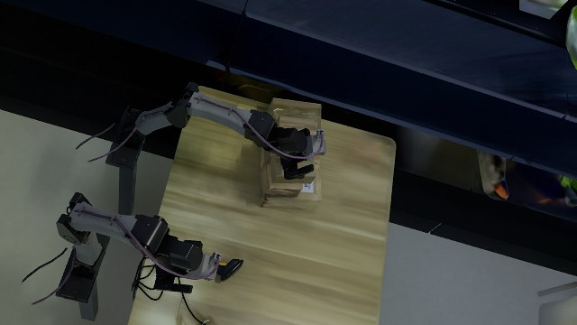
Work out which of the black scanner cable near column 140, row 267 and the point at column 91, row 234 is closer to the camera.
point at column 91, row 234
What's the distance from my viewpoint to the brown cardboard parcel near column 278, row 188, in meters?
2.06
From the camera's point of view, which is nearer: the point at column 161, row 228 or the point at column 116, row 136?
point at column 161, row 228
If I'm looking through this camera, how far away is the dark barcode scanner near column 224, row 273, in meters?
2.04
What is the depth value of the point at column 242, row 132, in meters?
1.83
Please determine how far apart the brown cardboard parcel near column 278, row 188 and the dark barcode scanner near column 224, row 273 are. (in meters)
0.32
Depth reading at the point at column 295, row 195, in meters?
2.14
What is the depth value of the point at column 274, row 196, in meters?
2.12
